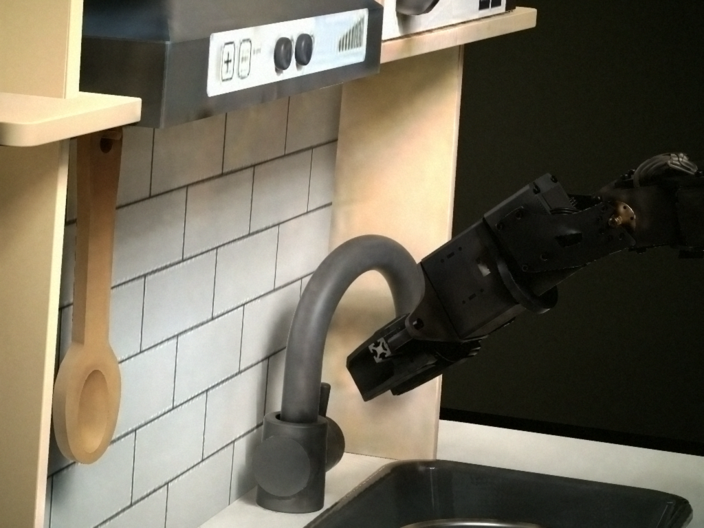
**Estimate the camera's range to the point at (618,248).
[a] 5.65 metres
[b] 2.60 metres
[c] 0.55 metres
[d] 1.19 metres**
[d]

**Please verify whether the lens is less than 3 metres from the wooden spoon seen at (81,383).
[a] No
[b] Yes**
[b]

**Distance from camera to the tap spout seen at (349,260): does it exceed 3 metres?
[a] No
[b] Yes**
[a]

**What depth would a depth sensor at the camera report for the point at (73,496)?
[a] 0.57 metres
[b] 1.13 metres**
[b]

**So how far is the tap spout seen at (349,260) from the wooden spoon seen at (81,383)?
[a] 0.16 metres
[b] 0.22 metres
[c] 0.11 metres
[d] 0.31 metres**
[d]

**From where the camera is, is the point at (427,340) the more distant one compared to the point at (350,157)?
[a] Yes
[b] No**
[b]

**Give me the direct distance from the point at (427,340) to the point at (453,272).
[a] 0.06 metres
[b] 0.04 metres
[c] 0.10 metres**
[b]

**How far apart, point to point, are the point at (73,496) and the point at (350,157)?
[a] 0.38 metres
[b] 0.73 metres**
[a]

